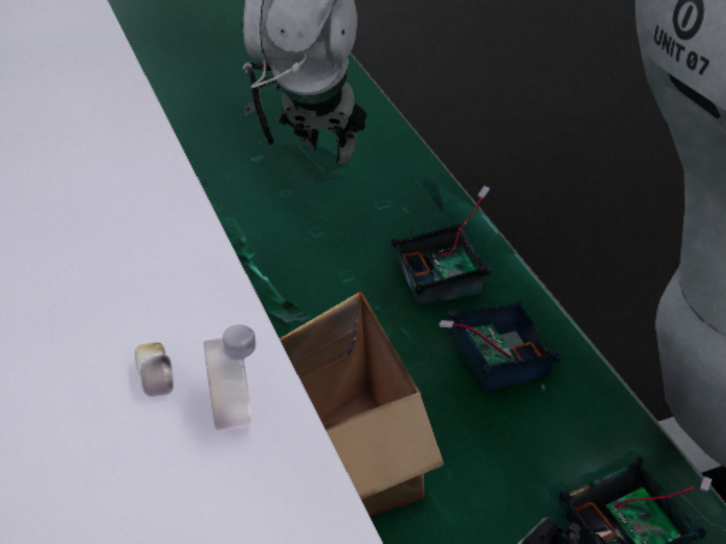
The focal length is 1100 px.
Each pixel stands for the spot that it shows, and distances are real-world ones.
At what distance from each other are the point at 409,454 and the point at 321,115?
0.423 m

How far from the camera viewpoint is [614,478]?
1029mm

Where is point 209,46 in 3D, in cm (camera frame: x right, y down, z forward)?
(-24.9, -36.6, 177.6)

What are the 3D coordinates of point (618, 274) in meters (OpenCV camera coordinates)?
(0.600, 0.005, 2.576)

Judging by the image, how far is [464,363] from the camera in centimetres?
119.8

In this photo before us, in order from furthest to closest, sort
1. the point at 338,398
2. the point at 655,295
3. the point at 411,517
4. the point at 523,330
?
the point at 655,295 → the point at 523,330 → the point at 338,398 → the point at 411,517

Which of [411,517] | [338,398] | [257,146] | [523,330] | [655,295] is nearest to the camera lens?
[411,517]

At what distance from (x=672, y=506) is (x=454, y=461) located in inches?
8.42

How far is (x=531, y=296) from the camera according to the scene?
128.4cm

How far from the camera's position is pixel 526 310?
4.149 ft

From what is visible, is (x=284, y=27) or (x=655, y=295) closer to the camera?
(x=284, y=27)

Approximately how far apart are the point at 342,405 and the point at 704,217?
0.407 meters

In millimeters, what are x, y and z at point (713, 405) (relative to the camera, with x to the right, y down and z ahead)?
(358, 137, 1120)

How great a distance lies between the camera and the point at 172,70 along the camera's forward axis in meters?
1.715

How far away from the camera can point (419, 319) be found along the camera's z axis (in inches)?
49.41

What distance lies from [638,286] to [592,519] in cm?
158.8

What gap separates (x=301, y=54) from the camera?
107.2cm

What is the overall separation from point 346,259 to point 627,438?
1.349 ft

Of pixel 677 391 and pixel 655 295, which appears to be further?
pixel 655 295

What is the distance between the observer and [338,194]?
144.9cm

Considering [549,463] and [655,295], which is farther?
[655,295]

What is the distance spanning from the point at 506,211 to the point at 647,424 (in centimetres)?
167.7

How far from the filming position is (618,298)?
98.76 inches
